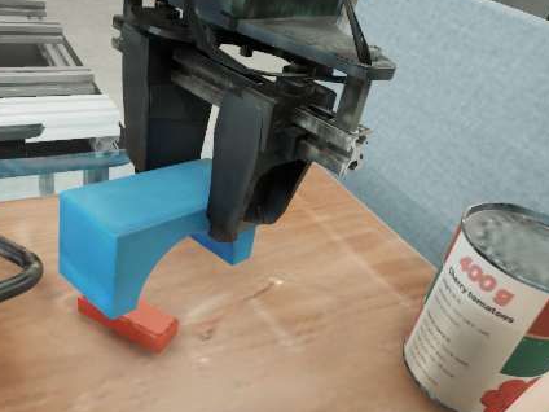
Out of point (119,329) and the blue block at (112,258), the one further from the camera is point (119,329).
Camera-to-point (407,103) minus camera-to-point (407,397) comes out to 16 centimeters.
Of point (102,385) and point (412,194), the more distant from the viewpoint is point (412,194).
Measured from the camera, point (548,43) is 34 centimeters away.
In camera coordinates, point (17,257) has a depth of 23 centimeters.
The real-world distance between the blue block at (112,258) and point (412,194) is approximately 30 centimeters.
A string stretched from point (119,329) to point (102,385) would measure 3 centimeters.
